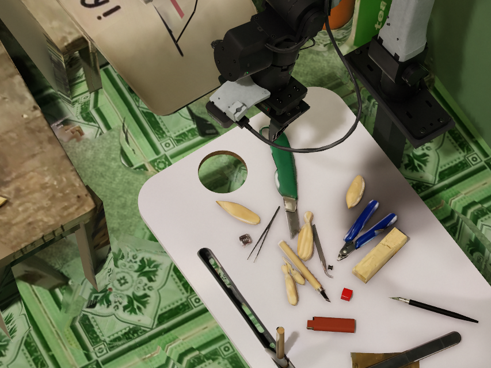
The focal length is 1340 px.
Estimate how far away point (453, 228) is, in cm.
239.3
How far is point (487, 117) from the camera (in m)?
2.426
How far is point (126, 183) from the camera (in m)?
2.450
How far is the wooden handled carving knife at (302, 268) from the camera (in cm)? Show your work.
Actual size ≈ 12.6 cm
Endpoints: (279, 241), (330, 302)
Size in the image = √((330 - 279)² + (302 - 241)²) = 80 px
Depth = focal length · actual size / size in the image = 1340 · 12.6 / 80 = 211.1 cm
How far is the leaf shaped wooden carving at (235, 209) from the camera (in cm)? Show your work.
Actual size ≈ 7.8 cm
Endpoints: (216, 200), (259, 222)
Size in the image = √((259 - 216)² + (222 - 200)²) = 48 px
Depth = focal length · actual size / size in the image = 1340 · 7.8 / 48 = 217.8 cm
